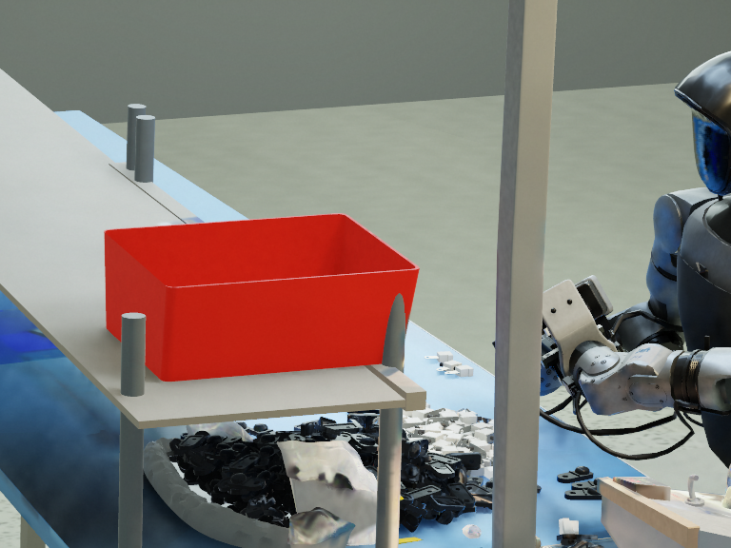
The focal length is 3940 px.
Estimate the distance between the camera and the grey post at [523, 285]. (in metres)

Approx. 4.02 metres

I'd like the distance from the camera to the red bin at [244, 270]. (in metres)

Approx. 4.18 metres

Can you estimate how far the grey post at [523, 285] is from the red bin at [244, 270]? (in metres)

Approx. 0.33 metres

